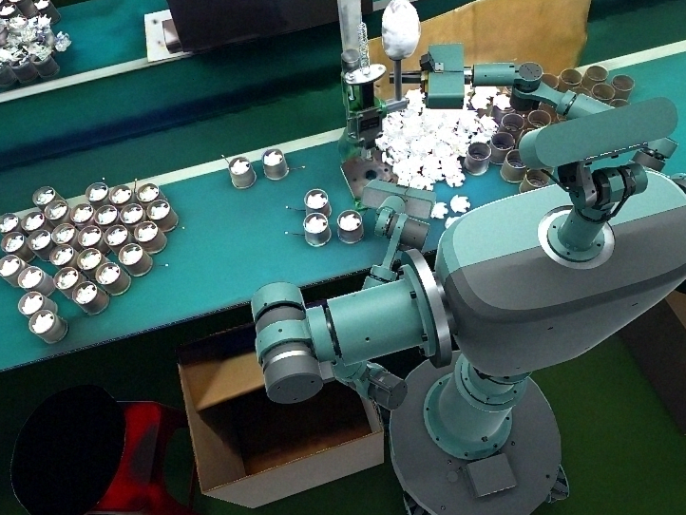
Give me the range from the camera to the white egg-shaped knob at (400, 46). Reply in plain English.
The white egg-shaped knob at (400, 46) appears at a camera distance of 1.07 m.

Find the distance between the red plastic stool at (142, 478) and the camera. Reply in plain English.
In this image, the depth of the red plastic stool at (142, 478) is roughly 1.42 m.

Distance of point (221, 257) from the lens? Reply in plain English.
Seen from the camera, point (221, 257) lies at a depth of 1.34 m.

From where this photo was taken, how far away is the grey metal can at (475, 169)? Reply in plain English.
The grey metal can at (475, 169) appears at a camera distance of 1.38 m.

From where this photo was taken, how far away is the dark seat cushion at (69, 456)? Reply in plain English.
The dark seat cushion at (69, 456) appears at a camera distance of 1.41 m.

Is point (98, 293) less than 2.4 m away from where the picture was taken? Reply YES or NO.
YES.

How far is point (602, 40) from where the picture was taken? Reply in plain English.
Point (602, 40) appears at a camera distance of 1.59 m.

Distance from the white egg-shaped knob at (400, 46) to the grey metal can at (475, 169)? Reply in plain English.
The grey metal can at (475, 169) and the white egg-shaped knob at (400, 46) sit about 0.42 m from each other.

